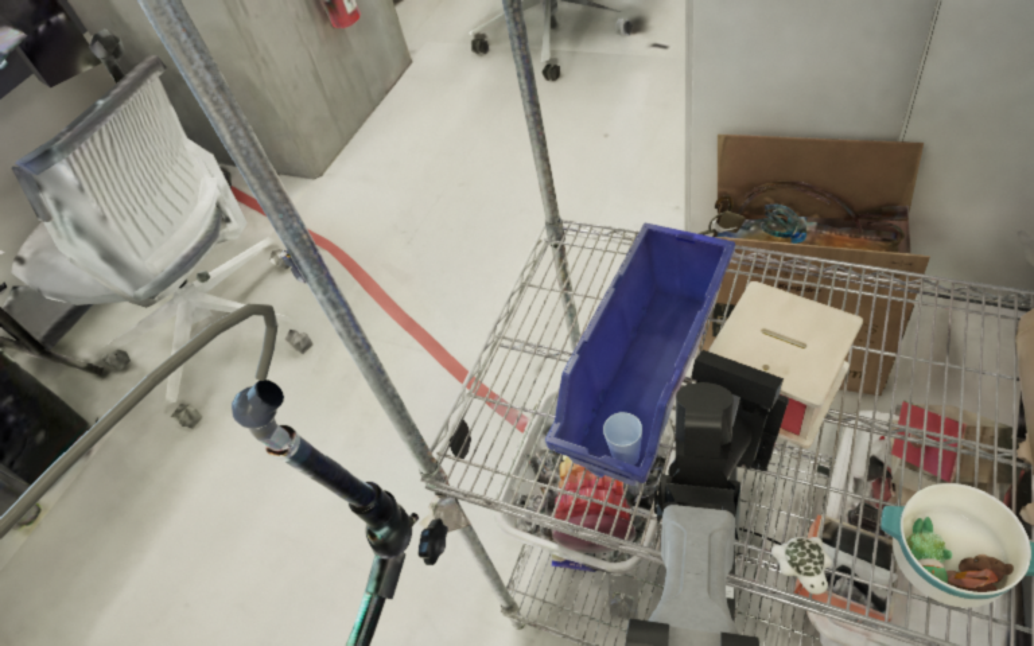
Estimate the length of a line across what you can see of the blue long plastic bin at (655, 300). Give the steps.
Actual span ≈ 14.3 cm
Edge pixels: (585, 328), (689, 368)
Span in the image = √((689 - 585)² + (368 - 328)²) = 111 px
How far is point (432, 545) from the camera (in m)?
0.551
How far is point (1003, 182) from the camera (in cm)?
158.5
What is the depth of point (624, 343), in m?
1.073
